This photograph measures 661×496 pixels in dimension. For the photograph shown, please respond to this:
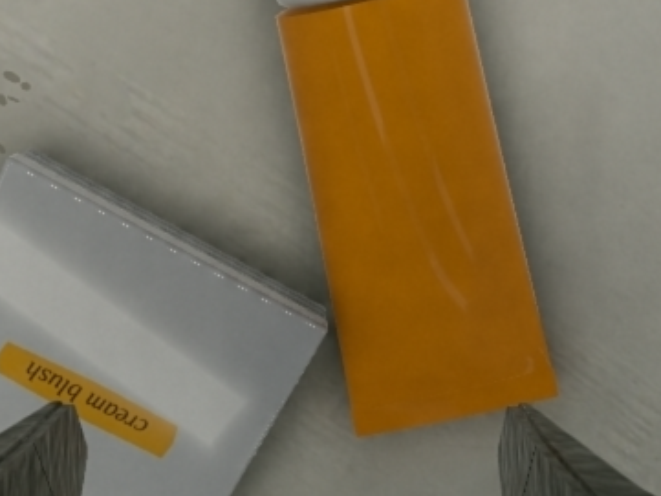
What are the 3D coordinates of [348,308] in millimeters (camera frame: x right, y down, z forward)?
(4, 12, 233)

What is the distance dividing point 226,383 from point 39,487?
0.107 meters

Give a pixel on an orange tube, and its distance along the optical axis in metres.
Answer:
[400,134], 0.215 metres

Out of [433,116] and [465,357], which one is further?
[465,357]

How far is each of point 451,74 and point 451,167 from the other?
0.67 inches

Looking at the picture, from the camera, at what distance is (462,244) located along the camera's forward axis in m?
0.224

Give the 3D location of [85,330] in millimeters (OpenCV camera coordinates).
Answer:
(-49, 17, 232)

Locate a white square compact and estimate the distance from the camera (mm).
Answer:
[163,463], 238 mm

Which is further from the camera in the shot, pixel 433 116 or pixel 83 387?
pixel 83 387

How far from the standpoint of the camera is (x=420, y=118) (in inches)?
8.42

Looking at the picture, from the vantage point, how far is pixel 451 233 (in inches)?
8.77

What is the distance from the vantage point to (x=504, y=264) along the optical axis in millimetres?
230

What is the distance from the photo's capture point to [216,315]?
0.757 ft

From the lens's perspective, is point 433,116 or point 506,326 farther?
point 506,326

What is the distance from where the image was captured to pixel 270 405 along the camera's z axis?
9.25 inches

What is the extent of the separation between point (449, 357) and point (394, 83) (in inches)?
2.32

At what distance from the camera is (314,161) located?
223mm

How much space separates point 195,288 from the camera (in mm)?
229
